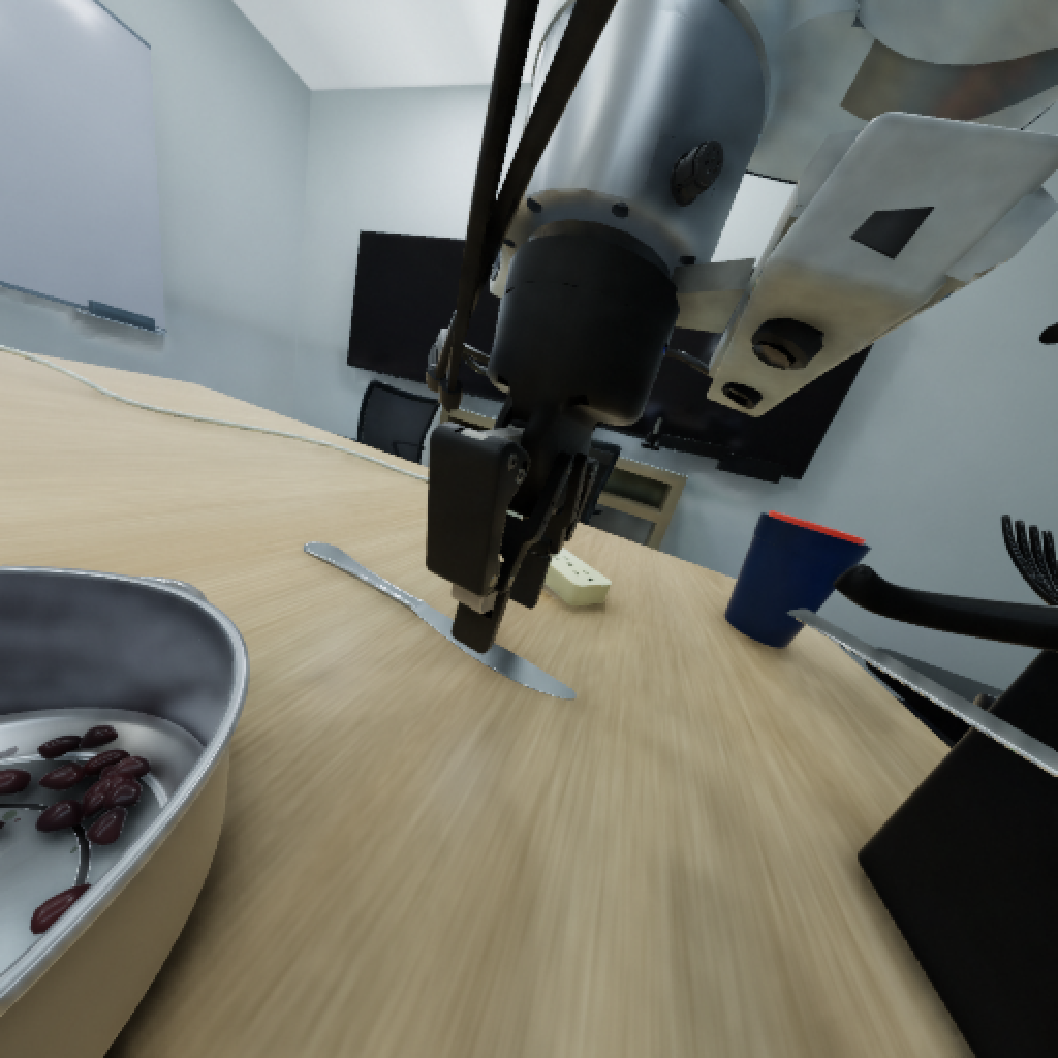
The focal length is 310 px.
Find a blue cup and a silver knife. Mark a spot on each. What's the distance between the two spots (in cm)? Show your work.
Blue cup: pixel (792, 571), depth ≈ 28.2 cm
Silver knife: pixel (494, 656), depth ≈ 18.6 cm
Difference in the image plane ≈ 26.2 cm
Depth difference = 28.2 - 18.6 = 9.6 cm
Straight-line distance = √(difference in the image plane² + depth difference²) = √(26.2² + 9.6²) = 27.9 cm
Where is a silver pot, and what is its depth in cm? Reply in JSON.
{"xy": [131, 643], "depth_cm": 9.8}
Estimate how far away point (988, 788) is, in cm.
10.3
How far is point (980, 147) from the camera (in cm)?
5.5
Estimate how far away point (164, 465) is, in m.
0.31
